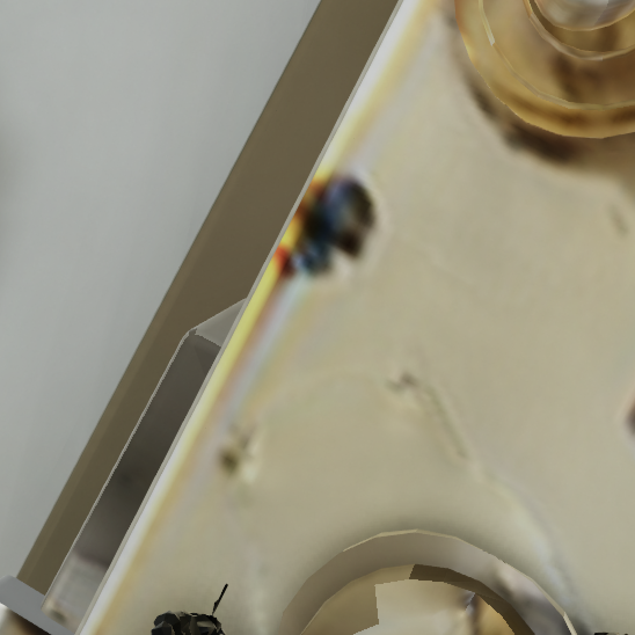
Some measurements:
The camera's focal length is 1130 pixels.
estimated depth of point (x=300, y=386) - 4.0 in.
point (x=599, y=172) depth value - 3.7 in.
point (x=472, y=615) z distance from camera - 3.6 in.
